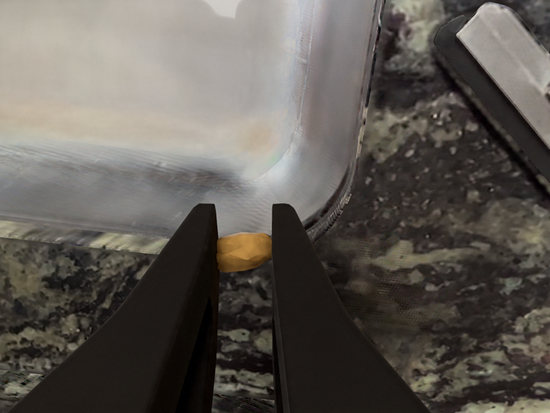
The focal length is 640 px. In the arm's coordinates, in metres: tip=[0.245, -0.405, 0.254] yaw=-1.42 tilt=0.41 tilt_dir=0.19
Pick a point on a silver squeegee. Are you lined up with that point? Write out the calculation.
Silver squeegee: pixel (493, 71)
Spot straight below the gripper: (275, 35)
Error right in the image ≈ 0.112 m
Error up in the image ≈ -0.009 m
Image right, in the arm's axes = (cos(yaw), sin(yaw)) = (cos(-1.42), sin(-1.42)) = (0.150, -0.989)
Image up, in the arm's axes = (-sin(yaw), cos(yaw)) = (0.989, 0.150)
Move = error right × image right + error up × image up = 0.112 × (0.150, -0.989) + (-0.009) × (0.989, 0.150) = (0.008, -0.112) m
Target = tip + move = (0.245, -0.405) + (0.008, -0.112) = (0.253, -0.517) m
Length of the move = √(0.008² + (-0.112)²) = 0.112 m
Lined up (within 0.02 m)? 0.112 ≥ 0.02, so no
